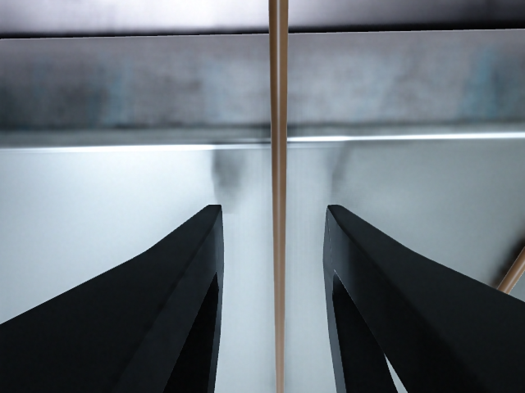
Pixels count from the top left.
For alignment with the point at (168, 214), is a rightward move of the end effector required? nope
Q: how far are the fingertips from the skewer at (279, 246) (centimeters)? About 1.1 cm.
Side offset from my fingertips to the point at (246, 38) (centimeters)? About 0.6 cm left, I think.
What is the separation between the fingertips and the point at (353, 97) (centimeters)? Looks like 3.2 cm.
Estimate how far from the lens the point at (246, 38) is. I need it in centimeters. Somewhere near 12.0 cm.
